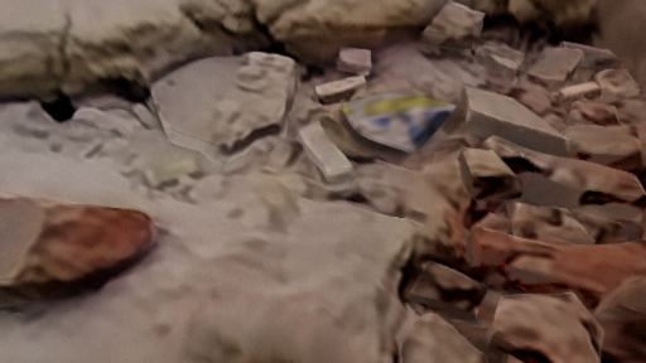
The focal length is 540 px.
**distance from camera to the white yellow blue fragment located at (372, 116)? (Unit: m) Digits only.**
0.267

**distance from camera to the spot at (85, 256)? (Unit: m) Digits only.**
0.195

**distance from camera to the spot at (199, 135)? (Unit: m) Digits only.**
0.272

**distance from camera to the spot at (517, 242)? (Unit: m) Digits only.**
0.193

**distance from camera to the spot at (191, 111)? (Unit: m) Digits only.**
0.282

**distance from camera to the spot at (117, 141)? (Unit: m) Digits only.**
0.281

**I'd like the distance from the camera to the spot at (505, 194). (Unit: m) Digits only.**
0.227

